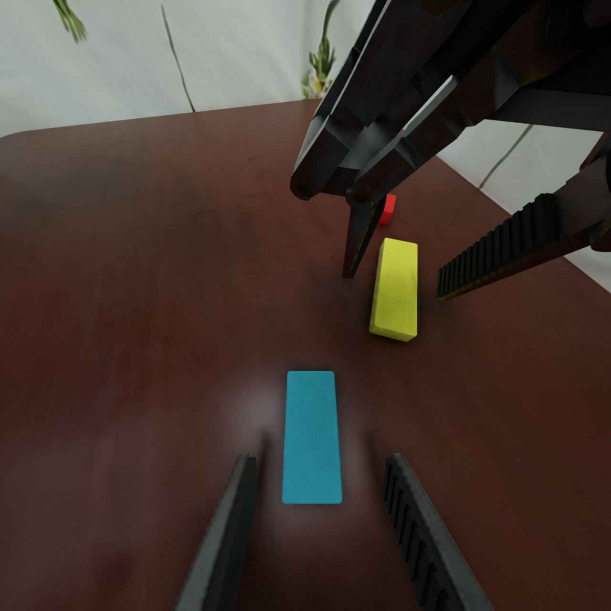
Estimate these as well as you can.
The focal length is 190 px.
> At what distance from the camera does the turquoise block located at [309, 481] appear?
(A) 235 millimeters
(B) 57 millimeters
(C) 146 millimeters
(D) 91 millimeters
(D) 91 millimeters
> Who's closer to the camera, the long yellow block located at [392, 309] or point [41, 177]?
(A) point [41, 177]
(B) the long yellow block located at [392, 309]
(B) the long yellow block located at [392, 309]
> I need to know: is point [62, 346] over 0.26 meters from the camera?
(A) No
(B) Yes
(A) No
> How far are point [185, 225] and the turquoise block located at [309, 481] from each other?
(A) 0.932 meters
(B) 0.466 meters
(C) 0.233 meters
(C) 0.233 meters
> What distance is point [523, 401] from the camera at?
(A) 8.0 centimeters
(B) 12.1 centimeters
(B) 12.1 centimeters
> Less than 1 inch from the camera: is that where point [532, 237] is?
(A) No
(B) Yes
(A) No
